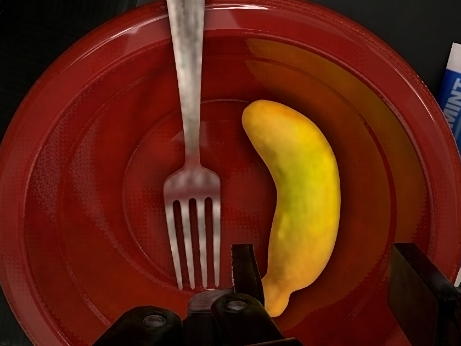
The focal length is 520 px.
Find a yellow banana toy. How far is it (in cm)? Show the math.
Position in the image: (309, 212)
Edges: (285, 105), (307, 286)
Apparent span = √((307 - 285)² + (286 - 105)²) = 182 px
Actual span ≈ 7.8 cm
Depth = focal length · actual span / apparent span = 520 · 7.8 / 182 = 22.3 cm
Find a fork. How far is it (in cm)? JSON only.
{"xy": [187, 51], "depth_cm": 17.1}
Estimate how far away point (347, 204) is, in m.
0.227
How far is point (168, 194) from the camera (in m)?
0.228
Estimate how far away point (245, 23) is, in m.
0.169
